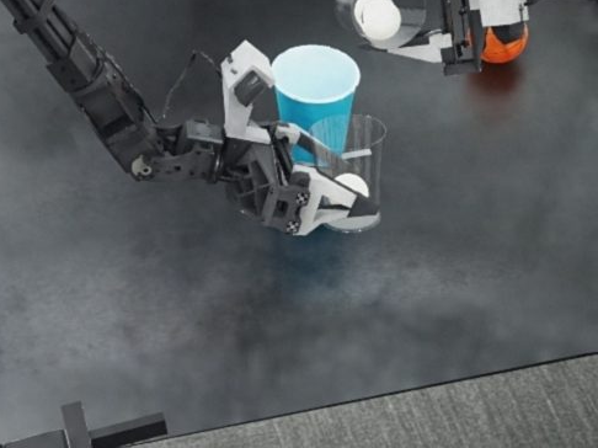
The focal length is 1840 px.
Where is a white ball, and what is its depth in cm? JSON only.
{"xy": [378, 21], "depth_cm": 177.5}
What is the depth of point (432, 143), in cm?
196.1
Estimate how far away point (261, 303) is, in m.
1.797
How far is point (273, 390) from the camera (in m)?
1.716
